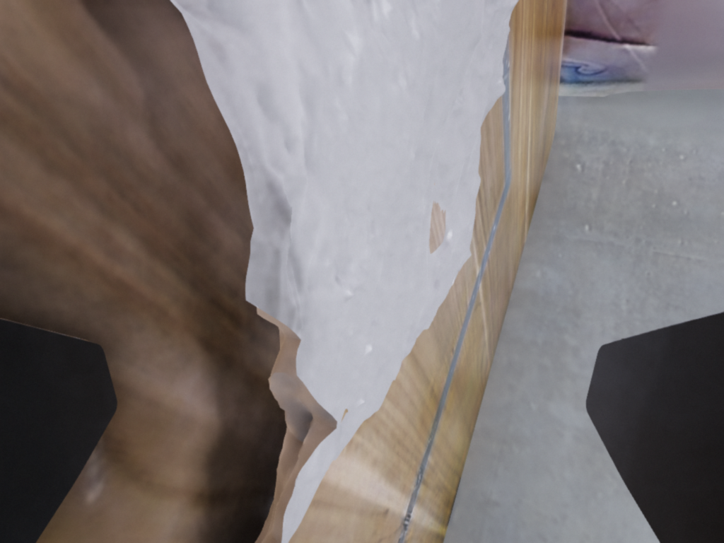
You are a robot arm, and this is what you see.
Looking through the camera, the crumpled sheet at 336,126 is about 14 cm away.
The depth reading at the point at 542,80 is 52 cm.
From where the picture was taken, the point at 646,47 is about 60 cm away.
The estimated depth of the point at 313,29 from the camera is 12 cm.
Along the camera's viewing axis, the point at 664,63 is 61 cm out.
